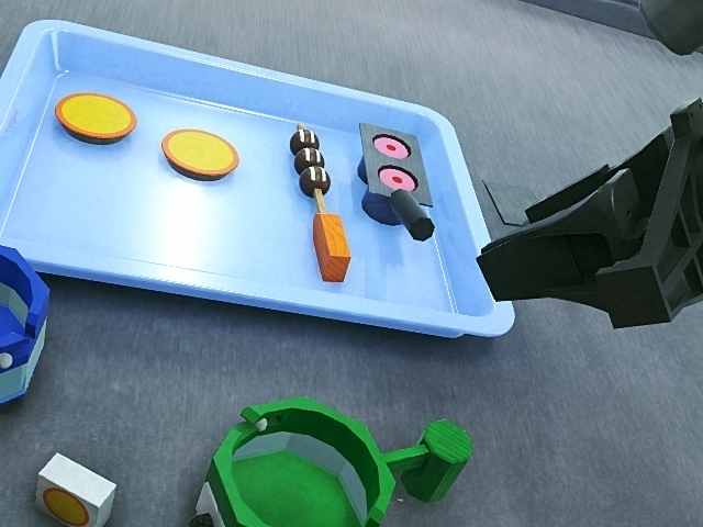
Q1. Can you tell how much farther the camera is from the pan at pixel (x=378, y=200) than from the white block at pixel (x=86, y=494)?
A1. about 0.245 meters

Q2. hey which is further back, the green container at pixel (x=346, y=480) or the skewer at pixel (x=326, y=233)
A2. the skewer

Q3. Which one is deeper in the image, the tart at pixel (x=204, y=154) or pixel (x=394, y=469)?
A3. the tart at pixel (x=204, y=154)

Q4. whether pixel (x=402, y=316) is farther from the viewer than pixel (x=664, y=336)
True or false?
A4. false

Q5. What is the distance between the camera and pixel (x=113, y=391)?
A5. about 0.423 meters

